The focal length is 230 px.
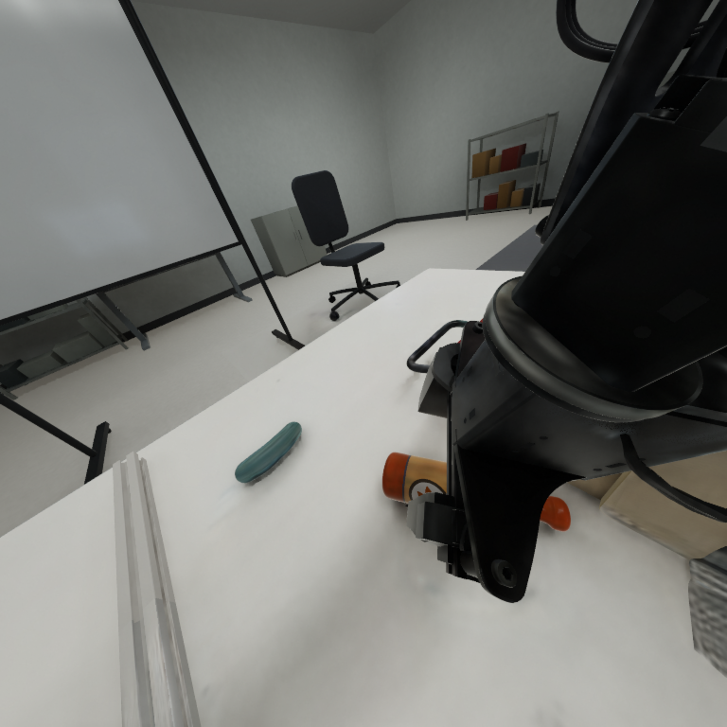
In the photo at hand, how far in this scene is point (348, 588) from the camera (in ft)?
0.487

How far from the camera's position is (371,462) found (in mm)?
212

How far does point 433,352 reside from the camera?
12.44 inches

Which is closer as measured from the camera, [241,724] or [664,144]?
[664,144]

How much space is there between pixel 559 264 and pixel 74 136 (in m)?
1.758

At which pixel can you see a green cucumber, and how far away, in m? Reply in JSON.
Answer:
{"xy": [257, 462], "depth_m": 0.215}

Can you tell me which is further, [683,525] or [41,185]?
[41,185]

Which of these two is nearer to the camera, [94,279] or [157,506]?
[157,506]

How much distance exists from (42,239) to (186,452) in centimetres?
147.1

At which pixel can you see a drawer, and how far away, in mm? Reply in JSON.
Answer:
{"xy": [421, 351], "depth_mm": 247}

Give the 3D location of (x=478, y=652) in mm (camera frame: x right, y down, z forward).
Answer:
(58, 146, 118)

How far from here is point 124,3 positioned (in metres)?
0.927

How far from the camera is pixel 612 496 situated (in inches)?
5.35

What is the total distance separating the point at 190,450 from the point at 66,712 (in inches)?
6.89

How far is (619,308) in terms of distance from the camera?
0.122 ft

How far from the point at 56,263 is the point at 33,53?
0.718 meters

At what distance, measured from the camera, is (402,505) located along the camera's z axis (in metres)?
0.179

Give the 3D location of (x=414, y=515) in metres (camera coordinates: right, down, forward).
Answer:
(0.023, 0.068, 0.105)

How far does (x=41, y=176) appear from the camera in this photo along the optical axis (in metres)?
0.929
